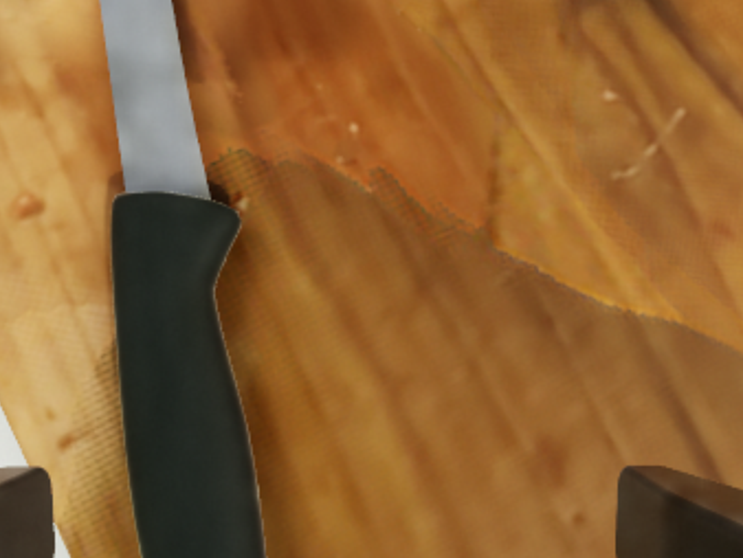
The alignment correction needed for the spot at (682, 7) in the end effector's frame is eighty-eight millimetres to the right and eighty millimetres up.
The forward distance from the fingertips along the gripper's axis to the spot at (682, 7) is one hundred fifty-six millimetres.
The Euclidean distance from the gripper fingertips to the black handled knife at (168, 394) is one hundred twelve millimetres.
